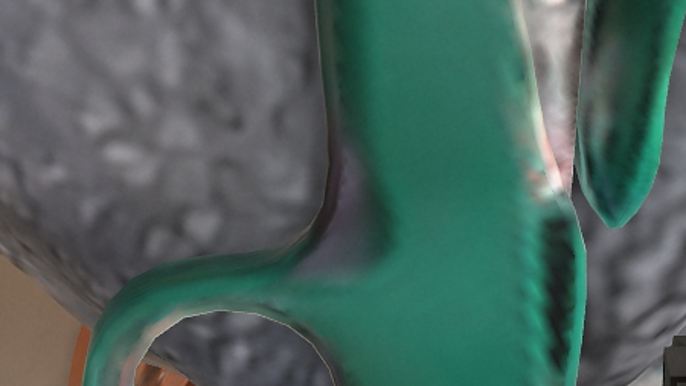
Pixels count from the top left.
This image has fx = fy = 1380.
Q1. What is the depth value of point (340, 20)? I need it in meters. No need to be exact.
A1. 0.12

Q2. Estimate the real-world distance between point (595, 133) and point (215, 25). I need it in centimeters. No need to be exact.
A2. 3

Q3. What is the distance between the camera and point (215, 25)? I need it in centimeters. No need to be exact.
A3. 12

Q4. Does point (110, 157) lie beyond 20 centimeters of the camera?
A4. no

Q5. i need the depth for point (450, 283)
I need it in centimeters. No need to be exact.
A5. 12

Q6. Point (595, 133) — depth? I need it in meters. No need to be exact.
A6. 0.12

